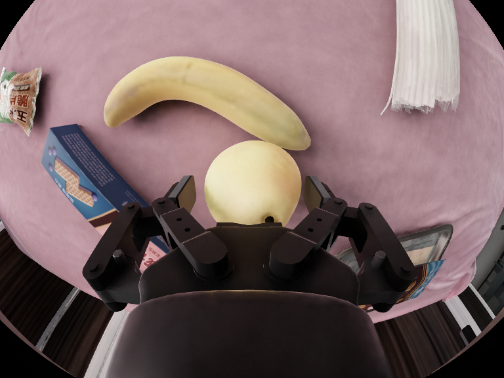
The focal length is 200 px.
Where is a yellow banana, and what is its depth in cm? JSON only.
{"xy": [152, 81], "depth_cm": 12.2}
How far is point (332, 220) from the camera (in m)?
0.082
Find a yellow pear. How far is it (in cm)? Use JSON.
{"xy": [266, 170], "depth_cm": 12.1}
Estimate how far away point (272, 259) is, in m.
0.062
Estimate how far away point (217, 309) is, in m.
0.027
